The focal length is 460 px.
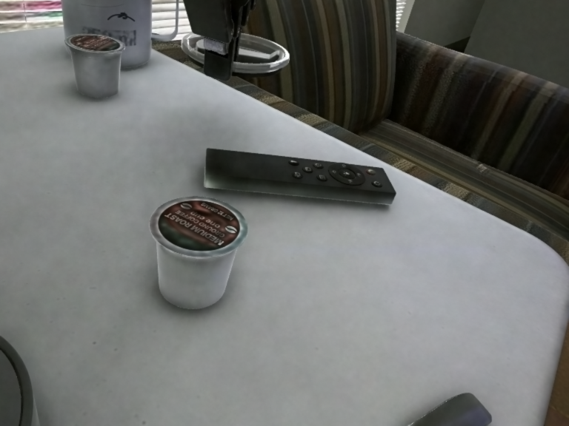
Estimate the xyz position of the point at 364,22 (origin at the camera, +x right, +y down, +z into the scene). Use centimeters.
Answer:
(16.3, -39.1, 93.8)

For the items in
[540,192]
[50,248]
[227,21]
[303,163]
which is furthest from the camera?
[540,192]

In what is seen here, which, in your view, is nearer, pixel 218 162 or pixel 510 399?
pixel 510 399

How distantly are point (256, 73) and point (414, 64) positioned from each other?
894mm

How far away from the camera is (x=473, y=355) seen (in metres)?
0.262

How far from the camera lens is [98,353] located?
218 millimetres

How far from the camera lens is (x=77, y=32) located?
460 mm

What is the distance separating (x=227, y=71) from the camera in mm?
355

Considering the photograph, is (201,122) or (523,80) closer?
(201,122)

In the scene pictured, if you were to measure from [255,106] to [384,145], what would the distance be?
61.6cm

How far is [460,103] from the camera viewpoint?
3.676 ft

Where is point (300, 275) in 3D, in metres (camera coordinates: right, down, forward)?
(0.010, 0.039, 0.288)

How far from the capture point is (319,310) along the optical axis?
0.875 ft

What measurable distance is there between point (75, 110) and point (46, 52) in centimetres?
13.8

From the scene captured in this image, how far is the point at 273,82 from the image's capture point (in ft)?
2.424

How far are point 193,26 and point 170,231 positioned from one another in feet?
0.503

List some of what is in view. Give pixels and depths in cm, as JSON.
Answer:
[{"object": "black remote control", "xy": [369, 186], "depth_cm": 36.2}, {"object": "white coffee pod", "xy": [100, 52], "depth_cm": 39.6}]

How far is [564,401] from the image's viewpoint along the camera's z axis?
0.299m
